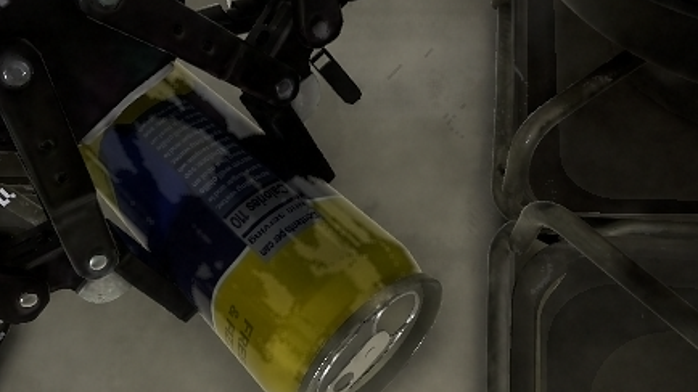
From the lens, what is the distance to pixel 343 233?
16.5 cm

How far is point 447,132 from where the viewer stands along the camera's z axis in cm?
25.0

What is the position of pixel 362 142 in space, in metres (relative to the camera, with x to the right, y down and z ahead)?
(0.005, -0.022, 0.254)

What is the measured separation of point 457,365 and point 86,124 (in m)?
0.130

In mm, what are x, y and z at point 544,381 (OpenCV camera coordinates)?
(59, 57, 198)

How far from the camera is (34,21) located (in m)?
0.126

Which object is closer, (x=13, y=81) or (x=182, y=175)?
(x=13, y=81)

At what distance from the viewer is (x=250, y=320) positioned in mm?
160

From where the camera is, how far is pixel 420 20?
29.0cm

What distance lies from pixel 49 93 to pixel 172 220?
0.196ft

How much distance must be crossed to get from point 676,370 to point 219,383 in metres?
0.144

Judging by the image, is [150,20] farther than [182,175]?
No

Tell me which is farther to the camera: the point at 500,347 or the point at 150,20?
the point at 500,347

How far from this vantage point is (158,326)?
218 millimetres

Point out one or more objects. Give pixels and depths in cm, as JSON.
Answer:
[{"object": "drink can", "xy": [270, 238], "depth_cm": 16.3}]

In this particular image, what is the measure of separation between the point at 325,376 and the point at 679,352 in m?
0.117

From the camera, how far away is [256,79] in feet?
0.538

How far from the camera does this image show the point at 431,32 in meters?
0.284
